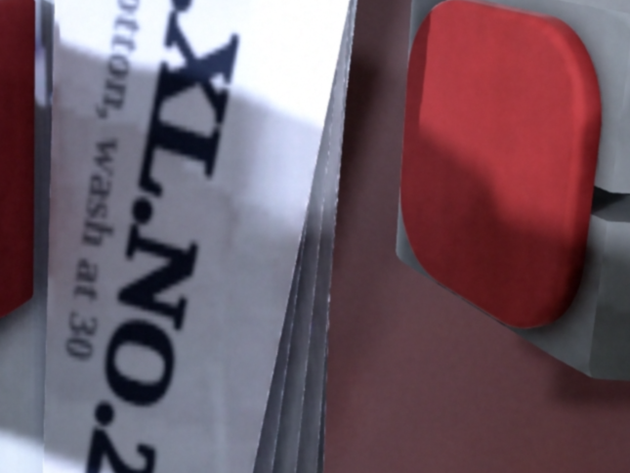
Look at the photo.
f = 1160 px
Is the surface at (80,338) less than 50 mm from the camera? Format: JSON
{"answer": false}
What's the camera depth reading for the surface at (62,65)? Give it in millimeters. Format: JSON
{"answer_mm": 112}
Estimate the distance from the camera to the surface at (273,185). Give it in millimeters. Format: JSON
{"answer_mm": 115}
